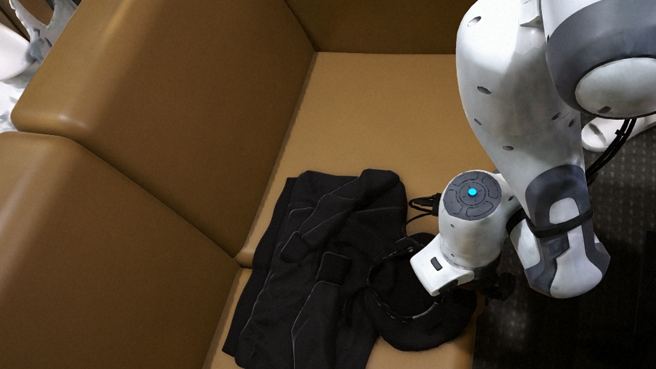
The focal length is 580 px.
Which is closer: the surface at column 443, row 143, the surface at column 180, row 289? -> The surface at column 180, row 289
Range to the surface at column 148, row 241 (m)? -> 0.99 m
The surface at column 357, row 292 — depth (m)? -> 1.08 m
